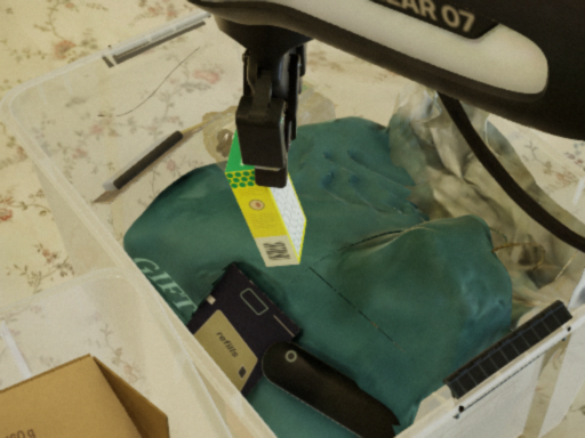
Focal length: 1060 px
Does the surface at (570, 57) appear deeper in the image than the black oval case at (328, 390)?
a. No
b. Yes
a
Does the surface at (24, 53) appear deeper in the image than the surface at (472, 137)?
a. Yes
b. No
a
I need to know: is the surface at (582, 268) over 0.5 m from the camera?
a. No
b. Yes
b
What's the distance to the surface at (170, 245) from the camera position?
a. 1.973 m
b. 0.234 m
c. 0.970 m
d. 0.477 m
c
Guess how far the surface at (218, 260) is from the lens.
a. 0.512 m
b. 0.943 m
b
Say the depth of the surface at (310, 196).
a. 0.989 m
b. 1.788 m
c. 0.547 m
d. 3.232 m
a
